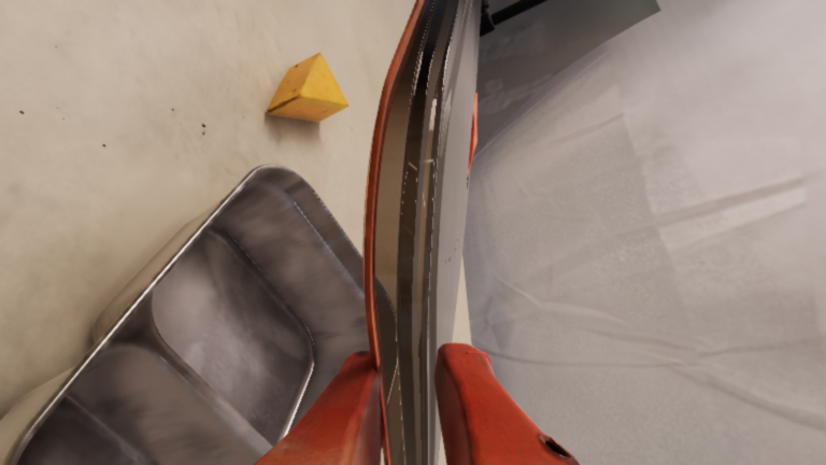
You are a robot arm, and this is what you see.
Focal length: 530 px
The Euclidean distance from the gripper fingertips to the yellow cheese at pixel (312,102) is 0.327 m.
